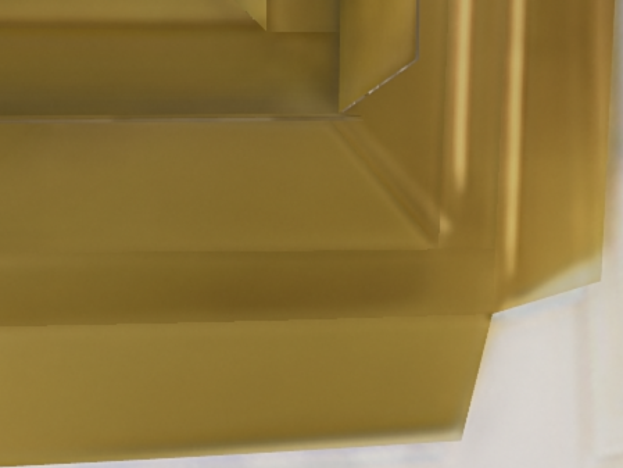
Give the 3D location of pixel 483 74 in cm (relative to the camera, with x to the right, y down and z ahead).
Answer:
(3.2, -3.0, 32.2)

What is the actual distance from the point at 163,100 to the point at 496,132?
101 mm

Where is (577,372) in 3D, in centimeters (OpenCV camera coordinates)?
(5.2, 2.7, 34.0)

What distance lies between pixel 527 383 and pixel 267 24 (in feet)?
0.38

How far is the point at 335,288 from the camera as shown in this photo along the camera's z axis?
0.31 m

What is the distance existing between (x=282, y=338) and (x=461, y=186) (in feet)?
0.15

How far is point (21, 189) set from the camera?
0.933 feet

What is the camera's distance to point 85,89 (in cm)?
23.5

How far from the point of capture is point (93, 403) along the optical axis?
0.29 metres

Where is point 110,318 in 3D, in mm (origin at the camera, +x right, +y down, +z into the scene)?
(-35, 15, 293)

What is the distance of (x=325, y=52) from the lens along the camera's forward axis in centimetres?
25.1

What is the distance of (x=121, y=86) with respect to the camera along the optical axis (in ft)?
0.78

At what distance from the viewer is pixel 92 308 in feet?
0.96

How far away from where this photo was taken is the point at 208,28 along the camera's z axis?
0.24 m

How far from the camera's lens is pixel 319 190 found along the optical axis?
30.9 centimetres

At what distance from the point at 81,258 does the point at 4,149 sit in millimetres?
23
